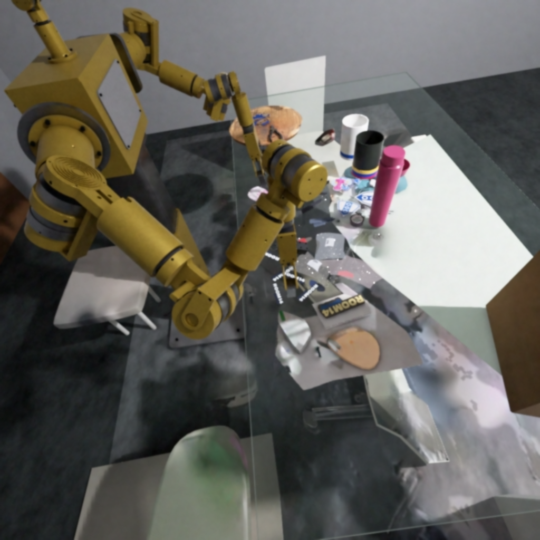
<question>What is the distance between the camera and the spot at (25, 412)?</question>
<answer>5.2 feet.</answer>
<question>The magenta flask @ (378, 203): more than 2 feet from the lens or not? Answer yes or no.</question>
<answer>Yes.</answer>
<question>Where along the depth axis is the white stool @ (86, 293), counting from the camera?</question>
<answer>4.8 feet.</answer>
